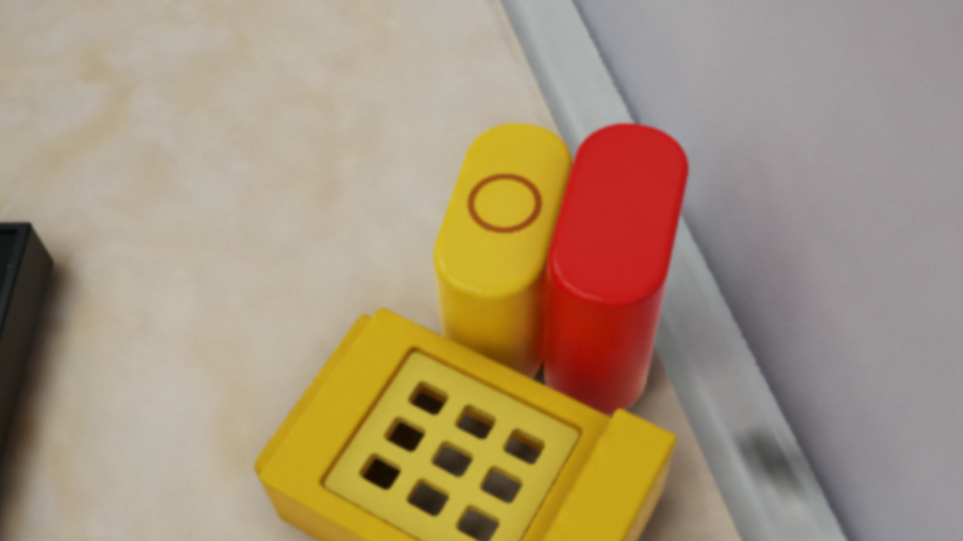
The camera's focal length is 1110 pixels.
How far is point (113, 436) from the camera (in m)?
0.351
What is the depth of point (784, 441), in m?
0.351
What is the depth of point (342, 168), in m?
0.404
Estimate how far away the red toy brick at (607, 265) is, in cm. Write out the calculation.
Real size ≈ 3.2 cm
Edges: (547, 254), (668, 278)
Size in pixels = sqrt((668 - 547)^2 + (278 - 254)^2) = 123 px
Depth = focal length * real size / size in pixels = 1110 * 3.2 / 123 = 28.9 cm
